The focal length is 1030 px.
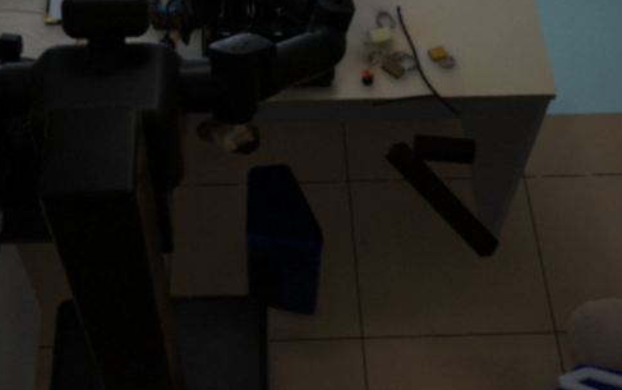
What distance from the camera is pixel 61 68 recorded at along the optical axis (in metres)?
1.773

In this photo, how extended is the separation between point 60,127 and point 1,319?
3.408ft

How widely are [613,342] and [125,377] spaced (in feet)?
4.481

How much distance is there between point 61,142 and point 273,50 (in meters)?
0.443

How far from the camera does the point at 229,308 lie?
9.087 feet

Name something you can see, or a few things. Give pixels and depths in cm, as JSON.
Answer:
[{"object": "blue box", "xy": [279, 275], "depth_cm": 282.5}]

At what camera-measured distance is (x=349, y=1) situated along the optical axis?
2.038 metres

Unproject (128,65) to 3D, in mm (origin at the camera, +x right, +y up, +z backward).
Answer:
(-318, 225, -1779)

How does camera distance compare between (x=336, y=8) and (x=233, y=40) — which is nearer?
(x=233, y=40)

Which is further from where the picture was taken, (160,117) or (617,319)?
(617,319)

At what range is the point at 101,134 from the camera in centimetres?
160.1

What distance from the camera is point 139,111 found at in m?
1.719

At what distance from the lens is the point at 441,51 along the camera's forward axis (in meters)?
2.471

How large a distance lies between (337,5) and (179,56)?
0.362 metres

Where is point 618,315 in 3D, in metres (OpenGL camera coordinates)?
(0.828, -0.323, -2.812)

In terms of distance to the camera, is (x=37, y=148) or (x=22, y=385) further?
(x=22, y=385)

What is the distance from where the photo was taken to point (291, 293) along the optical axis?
289.8cm

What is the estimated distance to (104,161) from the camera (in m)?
1.574
